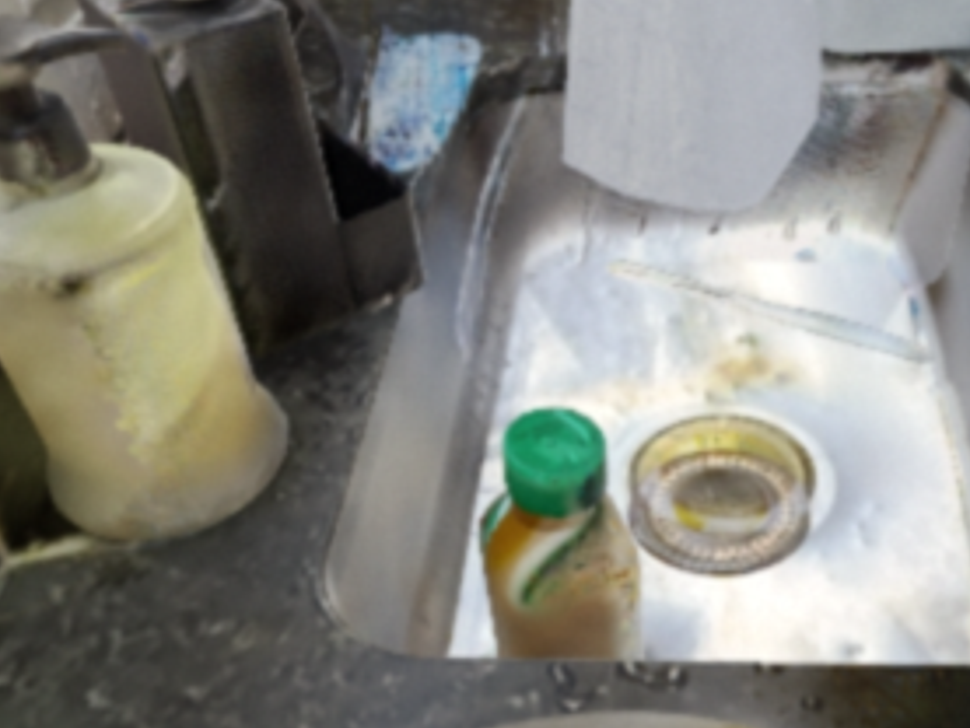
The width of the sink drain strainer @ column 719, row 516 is 3 inches.
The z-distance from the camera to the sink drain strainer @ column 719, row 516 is 23 inches.
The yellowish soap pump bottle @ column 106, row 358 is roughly 3 inches across.
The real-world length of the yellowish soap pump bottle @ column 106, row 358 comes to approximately 5 inches.
